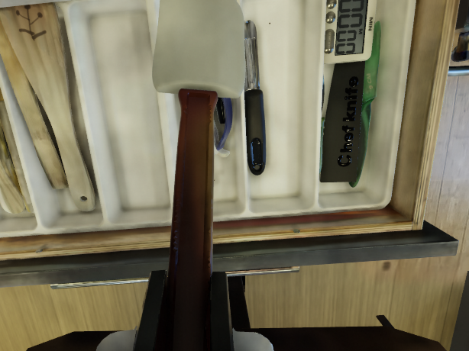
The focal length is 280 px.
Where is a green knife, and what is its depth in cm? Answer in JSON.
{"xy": [363, 146], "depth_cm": 38.6}
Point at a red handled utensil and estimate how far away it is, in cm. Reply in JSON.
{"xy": [210, 46], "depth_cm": 14.5}
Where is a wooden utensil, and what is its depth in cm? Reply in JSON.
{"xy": [40, 129], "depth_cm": 36.6}
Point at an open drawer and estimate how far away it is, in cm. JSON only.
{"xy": [367, 244], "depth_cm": 32.6}
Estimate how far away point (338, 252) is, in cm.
32.4
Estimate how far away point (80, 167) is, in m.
0.391
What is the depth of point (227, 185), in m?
0.416
